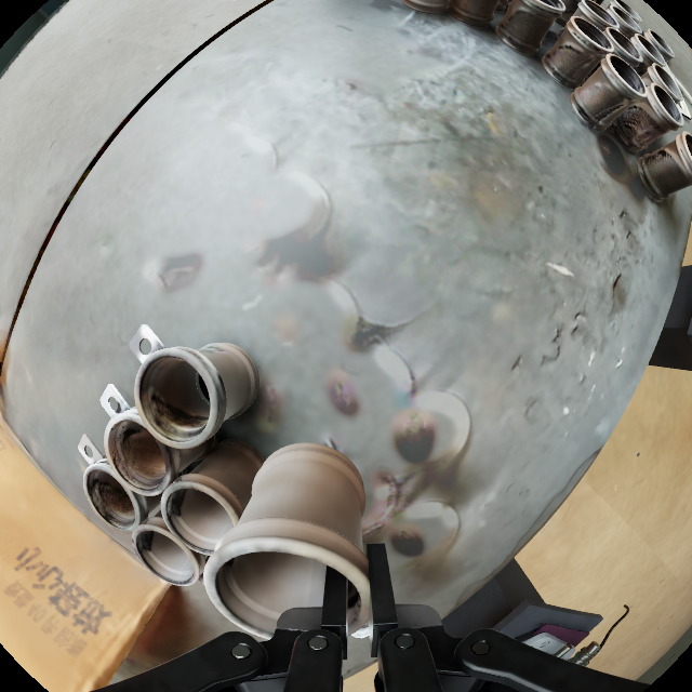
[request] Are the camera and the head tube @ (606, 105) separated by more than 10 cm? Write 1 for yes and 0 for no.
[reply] 1
